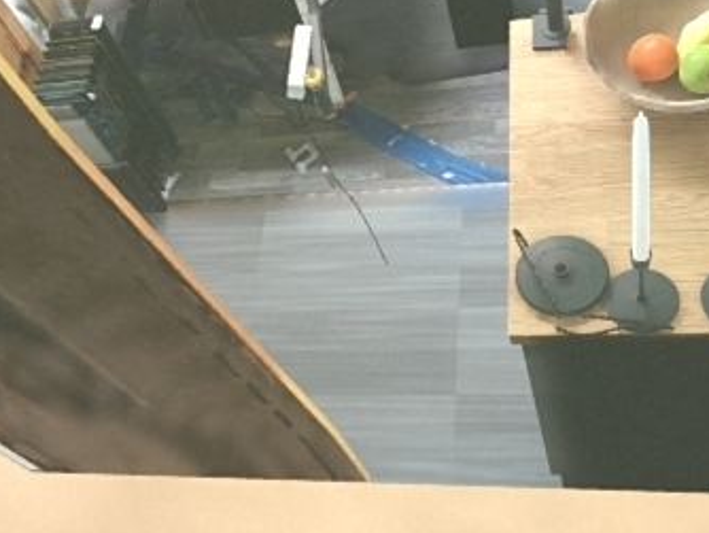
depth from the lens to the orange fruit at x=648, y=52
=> 5.5 ft
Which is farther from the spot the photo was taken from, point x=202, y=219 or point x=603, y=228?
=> point x=202, y=219
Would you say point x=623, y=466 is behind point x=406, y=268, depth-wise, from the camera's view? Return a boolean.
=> false
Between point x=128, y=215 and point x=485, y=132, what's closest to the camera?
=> point x=128, y=215
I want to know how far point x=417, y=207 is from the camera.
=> 8.9 ft
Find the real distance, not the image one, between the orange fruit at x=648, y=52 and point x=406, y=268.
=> 3.6 ft
